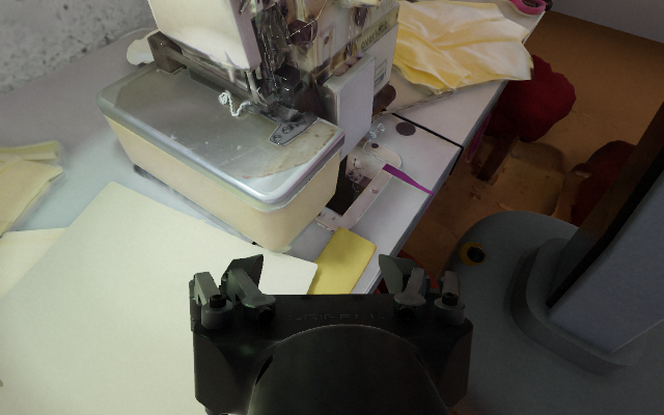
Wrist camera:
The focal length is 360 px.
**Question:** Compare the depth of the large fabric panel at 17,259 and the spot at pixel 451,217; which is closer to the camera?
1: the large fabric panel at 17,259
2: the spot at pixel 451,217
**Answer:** 1

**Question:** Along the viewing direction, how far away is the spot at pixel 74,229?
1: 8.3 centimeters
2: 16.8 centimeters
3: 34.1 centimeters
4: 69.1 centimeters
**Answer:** 3

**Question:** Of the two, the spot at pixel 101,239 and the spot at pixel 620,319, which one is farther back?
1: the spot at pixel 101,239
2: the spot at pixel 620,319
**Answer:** 2

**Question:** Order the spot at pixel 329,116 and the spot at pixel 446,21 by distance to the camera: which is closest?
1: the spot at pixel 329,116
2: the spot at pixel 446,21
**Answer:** 1

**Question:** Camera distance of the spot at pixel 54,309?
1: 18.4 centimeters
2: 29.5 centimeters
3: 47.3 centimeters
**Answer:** 2

